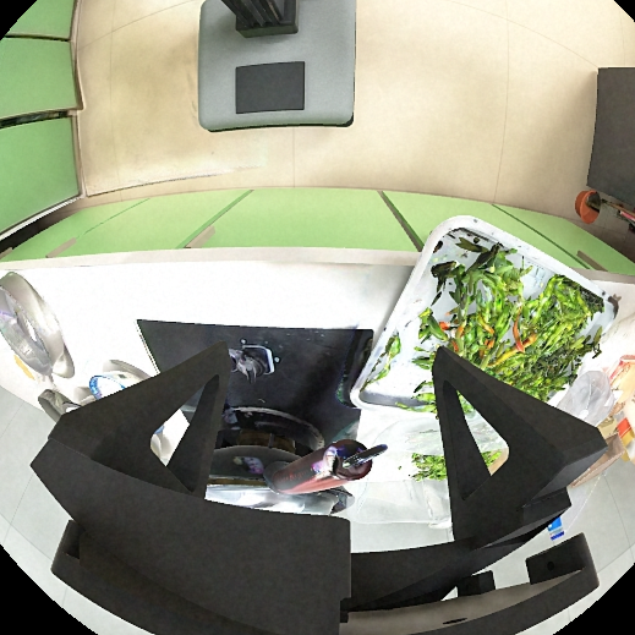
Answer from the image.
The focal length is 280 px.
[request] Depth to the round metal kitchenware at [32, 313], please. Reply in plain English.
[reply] The round metal kitchenware at [32, 313] appears at a camera distance of 0.307 metres.
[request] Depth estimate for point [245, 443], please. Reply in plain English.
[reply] Point [245, 443] appears at a camera distance of 0.470 metres.
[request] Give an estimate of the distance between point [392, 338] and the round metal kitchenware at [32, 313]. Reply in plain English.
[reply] distance from point [392, 338] to the round metal kitchenware at [32, 313] is roughly 0.566 metres
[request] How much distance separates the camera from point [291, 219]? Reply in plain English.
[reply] Point [291, 219] lies at roughly 0.594 metres from the camera.
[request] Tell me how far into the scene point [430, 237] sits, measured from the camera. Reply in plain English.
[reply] Point [430, 237] has a depth from the camera of 0.230 metres.
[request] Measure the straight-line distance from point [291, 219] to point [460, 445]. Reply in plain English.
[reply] Between point [291, 219] and point [460, 445], the distance is 0.580 metres.
